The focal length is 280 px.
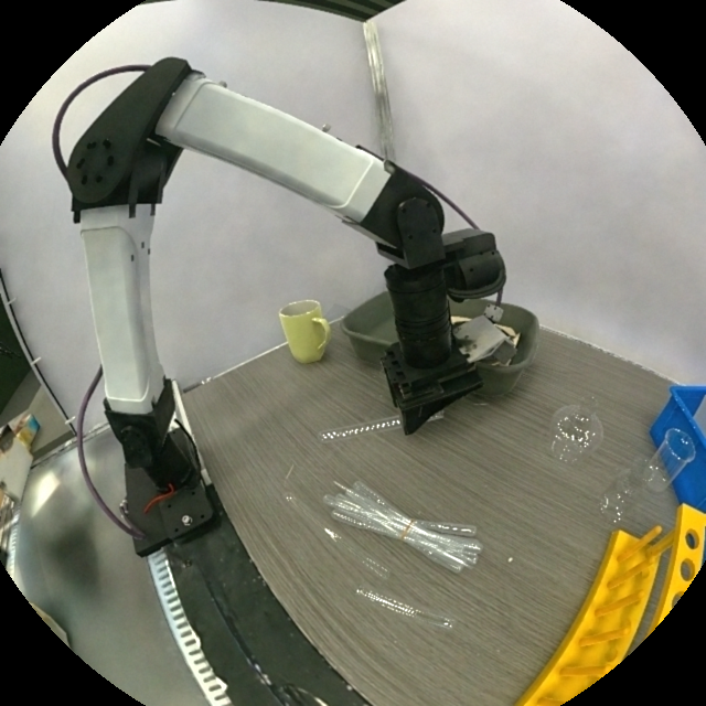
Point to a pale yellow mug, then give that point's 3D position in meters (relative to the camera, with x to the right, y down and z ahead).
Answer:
(300, 322), at (-0.094, -0.054, 0.496)

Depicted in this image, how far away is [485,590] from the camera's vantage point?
177mm

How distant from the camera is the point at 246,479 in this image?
0.33 meters

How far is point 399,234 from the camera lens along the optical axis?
0.20 metres

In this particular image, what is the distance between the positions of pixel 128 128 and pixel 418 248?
242 mm

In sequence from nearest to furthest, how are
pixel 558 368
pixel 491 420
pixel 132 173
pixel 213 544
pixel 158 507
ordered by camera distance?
pixel 132 173 → pixel 213 544 → pixel 158 507 → pixel 491 420 → pixel 558 368

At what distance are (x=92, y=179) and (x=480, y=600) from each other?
46.9 cm

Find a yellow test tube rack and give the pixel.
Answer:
(614, 536)

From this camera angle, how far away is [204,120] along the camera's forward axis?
0.433ft

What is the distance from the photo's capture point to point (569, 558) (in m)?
0.17

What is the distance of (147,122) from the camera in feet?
0.35

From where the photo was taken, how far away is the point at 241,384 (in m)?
0.52

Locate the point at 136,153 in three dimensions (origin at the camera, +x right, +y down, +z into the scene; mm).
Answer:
(-151, -138, 119)

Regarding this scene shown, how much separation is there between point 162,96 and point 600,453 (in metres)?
0.59

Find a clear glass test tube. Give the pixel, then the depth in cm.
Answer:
[439, 617], 15.3 cm

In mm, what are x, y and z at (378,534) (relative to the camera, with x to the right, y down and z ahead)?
(27, 190, 253)

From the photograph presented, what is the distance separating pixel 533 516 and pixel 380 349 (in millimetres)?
341

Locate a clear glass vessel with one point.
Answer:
(653, 460)

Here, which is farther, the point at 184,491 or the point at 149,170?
the point at 184,491

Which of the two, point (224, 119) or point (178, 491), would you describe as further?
point (178, 491)

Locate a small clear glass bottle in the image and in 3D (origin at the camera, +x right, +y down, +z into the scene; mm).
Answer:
(634,478), at (283, 126, 161)

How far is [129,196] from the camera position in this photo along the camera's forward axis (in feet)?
0.45
